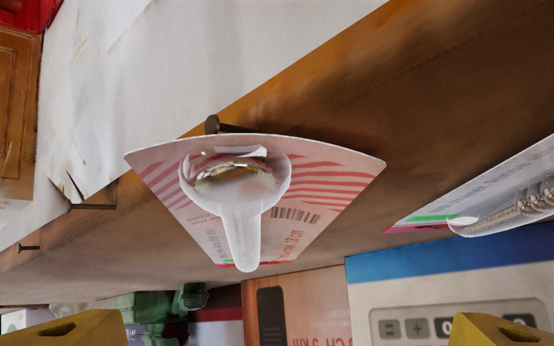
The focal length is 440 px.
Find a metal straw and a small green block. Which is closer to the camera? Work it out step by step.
Metal straw: at (233, 181), depth ≈ 9.8 cm
Small green block: at (198, 292), depth ≈ 44.2 cm
Compare the depths: 9.8 < 44.2
Closer to the camera: metal straw
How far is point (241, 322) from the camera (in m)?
0.47
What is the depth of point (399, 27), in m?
0.09
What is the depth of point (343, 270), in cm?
35.6
